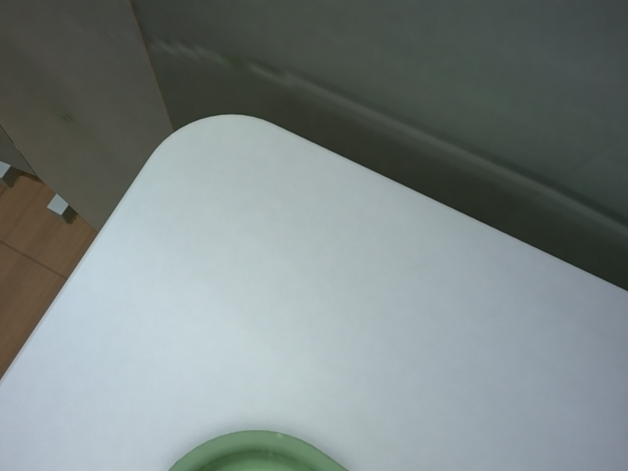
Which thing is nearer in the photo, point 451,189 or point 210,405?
point 210,405

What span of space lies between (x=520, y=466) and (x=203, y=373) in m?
0.11

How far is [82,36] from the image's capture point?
43.3cm

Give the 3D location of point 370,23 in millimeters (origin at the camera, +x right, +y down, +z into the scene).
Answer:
(19, -70, 277)

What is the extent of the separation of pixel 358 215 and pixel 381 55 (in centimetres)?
5.6

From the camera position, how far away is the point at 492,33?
25.3 cm

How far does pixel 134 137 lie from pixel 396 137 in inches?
9.31

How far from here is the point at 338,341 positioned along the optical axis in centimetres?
28.3

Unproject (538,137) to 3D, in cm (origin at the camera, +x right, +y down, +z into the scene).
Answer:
(7.6, -3.3, 28.9)

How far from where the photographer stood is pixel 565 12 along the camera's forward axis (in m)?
0.23

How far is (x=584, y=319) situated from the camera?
0.29m

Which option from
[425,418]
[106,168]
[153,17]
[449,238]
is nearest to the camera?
[425,418]

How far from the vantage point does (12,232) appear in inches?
43.53

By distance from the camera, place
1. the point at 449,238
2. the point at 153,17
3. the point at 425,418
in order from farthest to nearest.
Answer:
the point at 153,17 → the point at 449,238 → the point at 425,418

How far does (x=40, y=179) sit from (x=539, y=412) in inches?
38.45

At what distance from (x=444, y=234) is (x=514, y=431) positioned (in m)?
0.07

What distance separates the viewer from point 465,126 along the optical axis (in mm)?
305

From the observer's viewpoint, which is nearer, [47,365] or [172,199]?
[47,365]

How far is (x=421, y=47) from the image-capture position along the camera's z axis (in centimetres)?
27.6

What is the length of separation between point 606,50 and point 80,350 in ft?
0.62

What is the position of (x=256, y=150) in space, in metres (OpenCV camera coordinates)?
(-0.021, -0.031, 0.310)

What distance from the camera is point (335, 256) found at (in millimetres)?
294

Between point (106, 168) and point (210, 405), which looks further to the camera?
point (106, 168)
